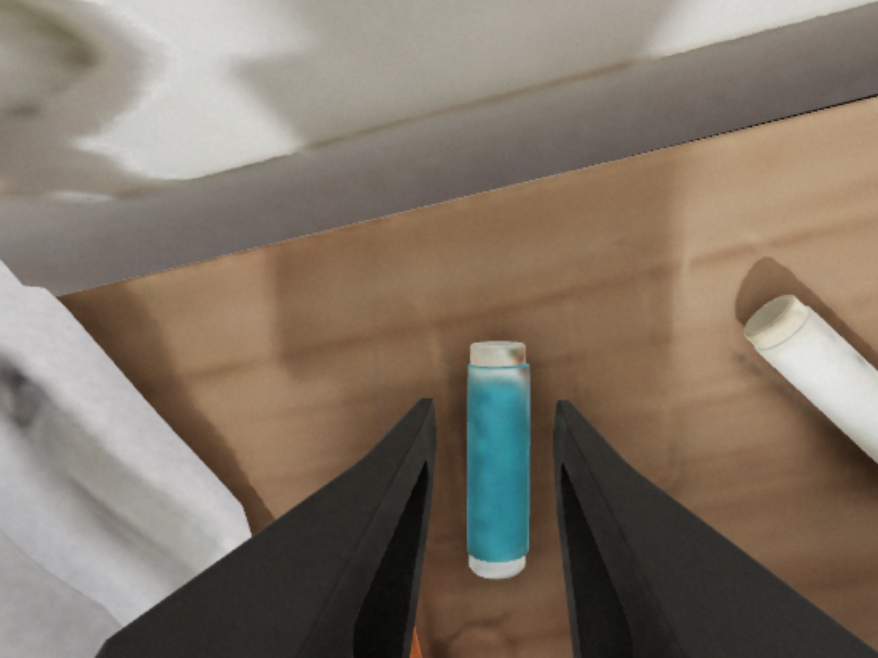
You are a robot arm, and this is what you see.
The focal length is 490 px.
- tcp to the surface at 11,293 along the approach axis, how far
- 2 centimeters
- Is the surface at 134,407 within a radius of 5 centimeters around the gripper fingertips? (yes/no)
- no
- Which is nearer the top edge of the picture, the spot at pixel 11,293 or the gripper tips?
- the spot at pixel 11,293
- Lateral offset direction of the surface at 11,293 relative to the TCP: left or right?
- left
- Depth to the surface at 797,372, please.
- 12 centimeters
